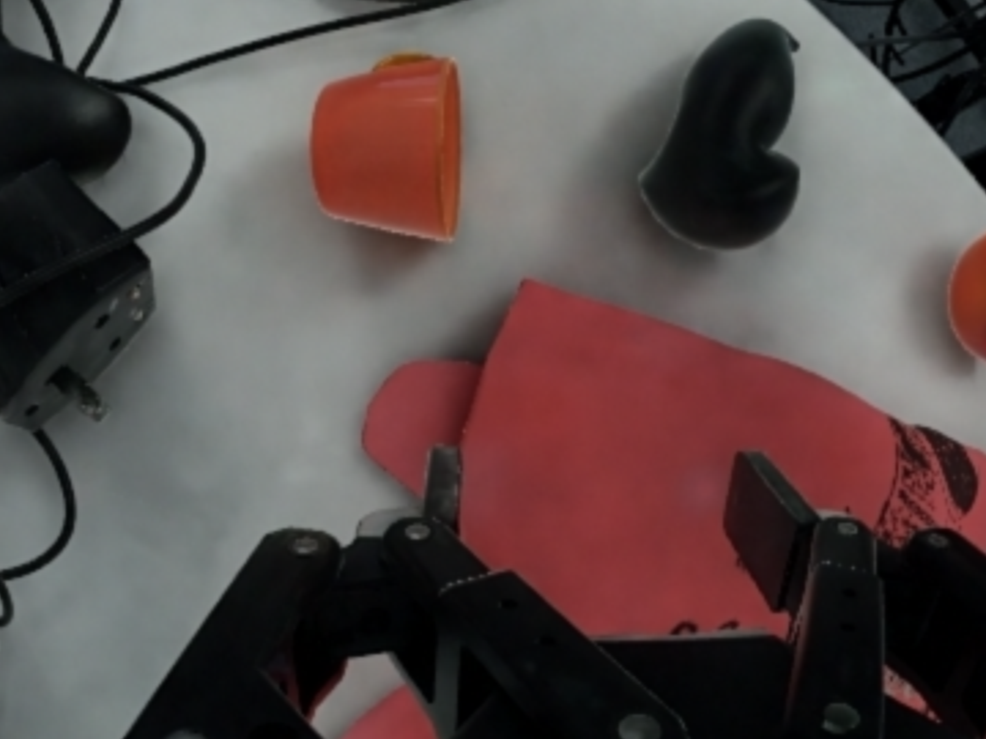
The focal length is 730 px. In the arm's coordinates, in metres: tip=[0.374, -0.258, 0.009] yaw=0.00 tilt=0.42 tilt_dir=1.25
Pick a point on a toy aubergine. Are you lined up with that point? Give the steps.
Toy aubergine: pixel (708, 138)
Going straight down, the gripper lands at: (541, 468)
Offset right in the image ≈ 0.051 m
Offset up in the image ≈ 0.108 m
Image right, in the arm's axes = (cos(yaw), sin(yaw)) = (cos(0.00), sin(0.00)) = (1.000, 0.000)
Image up, in the arm's axes = (-sin(yaw), cos(yaw)) = (0.000, 1.000)
Move = offset right × image right + offset up × image up = 0.051 × (1.000, 0.000) + 0.108 × (0.000, 1.000) = (0.051, 0.108) m
Target = tip + move = (0.374, -0.258) + (0.051, 0.108) = (0.425, -0.150) m
Distance to move = √(0.051² + 0.108²) = 0.119 m
Lined up (within 0.02 m)? 0.119 ≥ 0.02, so no
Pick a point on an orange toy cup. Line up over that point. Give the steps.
Orange toy cup: pixel (414, 105)
Going straight down, the gripper lands at: (541, 468)
Offset right in the image ≈ -0.046 m
Offset up in the image ≈ 0.100 m
Image right, in the arm's axes = (cos(yaw), sin(yaw)) = (cos(0.00), sin(0.00)) = (1.000, 0.000)
Image up, in the arm's axes = (-sin(yaw), cos(yaw)) = (0.000, 1.000)
Move = offset right × image right + offset up × image up = -0.046 × (1.000, 0.000) + 0.100 × (0.000, 1.000) = (-0.046, 0.100) m
Target = tip + move = (0.374, -0.258) + (-0.046, 0.100) = (0.328, -0.158) m
Distance to move = √((-0.046)² + 0.100²) = 0.110 m
Lined up before moving (within 0.02 m)? 0.110 ≥ 0.02, so no
